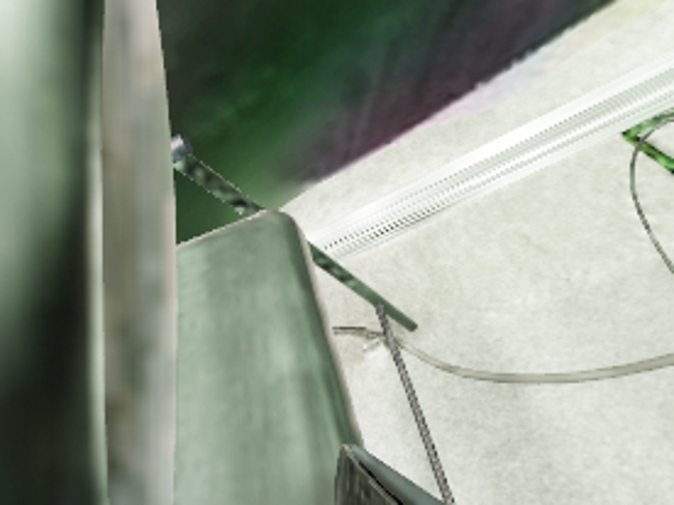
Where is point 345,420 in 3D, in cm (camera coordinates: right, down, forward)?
(-0.5, 13.0, 37.7)

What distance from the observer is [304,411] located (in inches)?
14.55

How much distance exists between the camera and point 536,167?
91.2 cm

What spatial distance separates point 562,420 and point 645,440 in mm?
77

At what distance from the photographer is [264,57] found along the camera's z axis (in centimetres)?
68.6

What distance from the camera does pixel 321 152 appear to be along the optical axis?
2.890ft

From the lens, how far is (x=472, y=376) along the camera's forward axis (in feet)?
2.491

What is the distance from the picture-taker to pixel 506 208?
89.6 centimetres

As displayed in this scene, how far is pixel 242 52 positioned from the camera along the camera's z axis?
26.09 inches

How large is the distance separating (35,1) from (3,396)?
0.023 meters

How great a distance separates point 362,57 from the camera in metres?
0.763

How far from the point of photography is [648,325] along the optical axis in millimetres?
745

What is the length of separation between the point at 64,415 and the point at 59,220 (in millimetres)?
12

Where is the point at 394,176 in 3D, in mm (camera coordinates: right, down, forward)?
(76, -144, 1011)

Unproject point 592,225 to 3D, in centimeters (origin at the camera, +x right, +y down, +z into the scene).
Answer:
(33.0, -3.4, 83.8)
